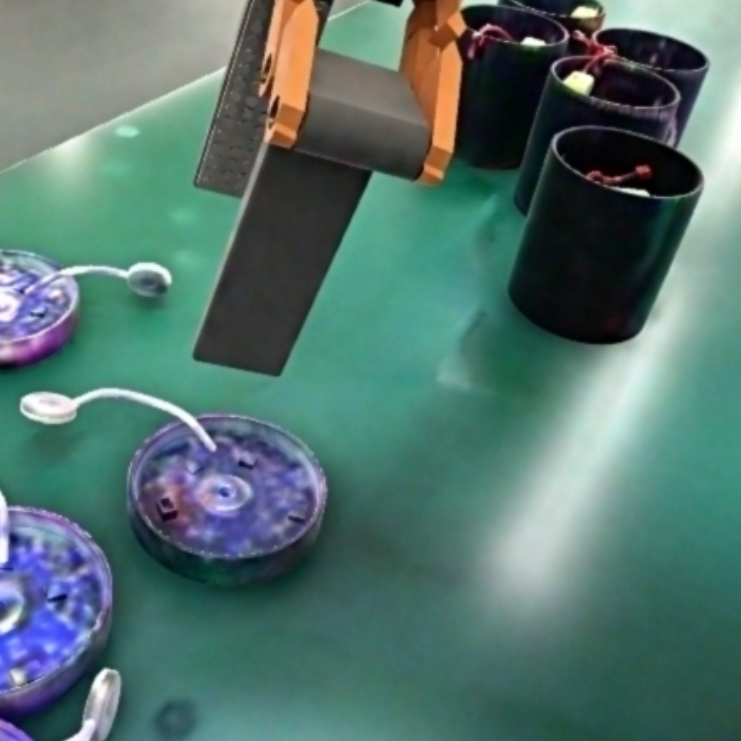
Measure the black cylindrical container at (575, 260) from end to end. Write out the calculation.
Actual span ≈ 9.3 cm
Opposite edges: (569, 338), (637, 134)
Span in the image = √((637 − 569)² + (338 − 134)²) = 215 px
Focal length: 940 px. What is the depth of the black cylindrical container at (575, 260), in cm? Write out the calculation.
Distance = focal length × actual span / span in the image = 940 × 9.3 / 215 = 40.7 cm
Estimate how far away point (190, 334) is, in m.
0.366
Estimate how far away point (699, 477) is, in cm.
33.6
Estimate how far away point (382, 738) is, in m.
0.242
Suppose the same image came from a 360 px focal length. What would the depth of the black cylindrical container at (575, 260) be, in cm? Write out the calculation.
Distance = focal length × actual span / span in the image = 360 × 9.3 / 215 = 15.6 cm
